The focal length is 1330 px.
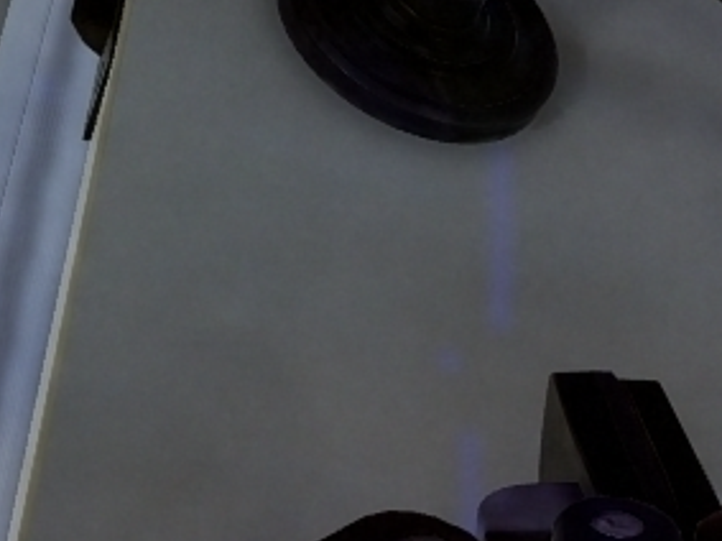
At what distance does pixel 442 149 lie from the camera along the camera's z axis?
0.908 ft

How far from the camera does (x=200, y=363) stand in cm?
22.0

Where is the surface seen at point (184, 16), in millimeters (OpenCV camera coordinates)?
(-36, -52, 270)

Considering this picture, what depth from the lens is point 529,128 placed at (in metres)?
0.292

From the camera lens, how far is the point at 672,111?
0.317 m

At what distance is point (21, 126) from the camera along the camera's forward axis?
590mm

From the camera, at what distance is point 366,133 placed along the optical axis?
0.270 m

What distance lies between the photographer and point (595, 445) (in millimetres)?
146

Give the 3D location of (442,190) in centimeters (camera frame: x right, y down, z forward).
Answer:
(1.6, -1.6, 26.9)

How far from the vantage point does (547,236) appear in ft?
0.897

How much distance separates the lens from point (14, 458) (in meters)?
0.486

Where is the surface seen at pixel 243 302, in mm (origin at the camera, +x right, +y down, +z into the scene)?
(-21, 6, 232)
